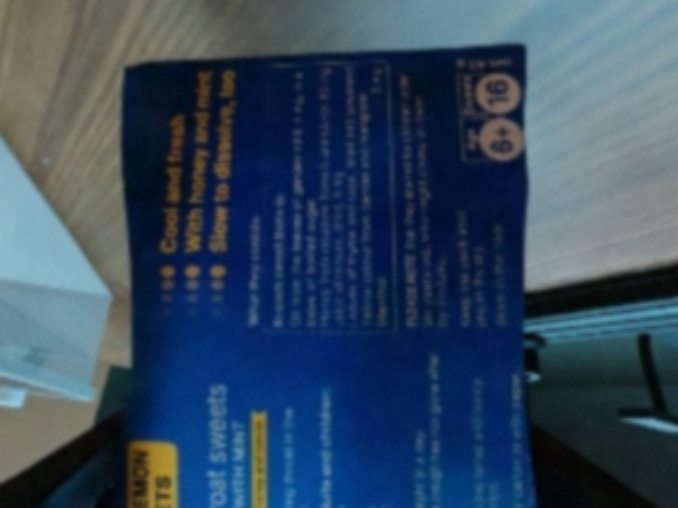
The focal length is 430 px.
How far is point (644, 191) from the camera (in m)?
0.178
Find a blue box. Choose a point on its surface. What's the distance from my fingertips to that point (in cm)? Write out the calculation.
Where the fingertips would meet: at (319, 430), depth ≈ 10.0 cm
Blue box: at (398, 460), depth ≈ 7.4 cm
Forward = object depth - fingertip depth = 7.4 - 10.0 = -2.6 cm
Right of the fingertips ≈ 1.2 cm
Down from the fingertips ≈ -0.4 cm
Distance = √(forward² + right² + down²) = √((-2.6)² + 1.2² + (-0.4)²) = 2.9 cm
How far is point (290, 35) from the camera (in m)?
0.130
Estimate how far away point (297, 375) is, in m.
0.076
